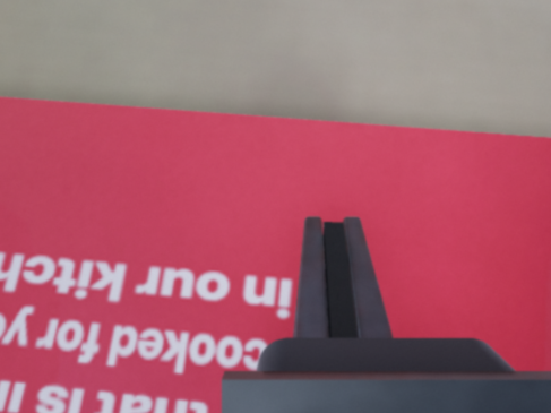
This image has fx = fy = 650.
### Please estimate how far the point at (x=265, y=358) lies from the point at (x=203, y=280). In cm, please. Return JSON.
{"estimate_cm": 13.6}

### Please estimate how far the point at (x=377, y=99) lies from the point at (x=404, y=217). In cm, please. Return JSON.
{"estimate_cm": 5.2}

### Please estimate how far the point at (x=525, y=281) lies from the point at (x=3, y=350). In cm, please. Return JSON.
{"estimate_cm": 15.2}

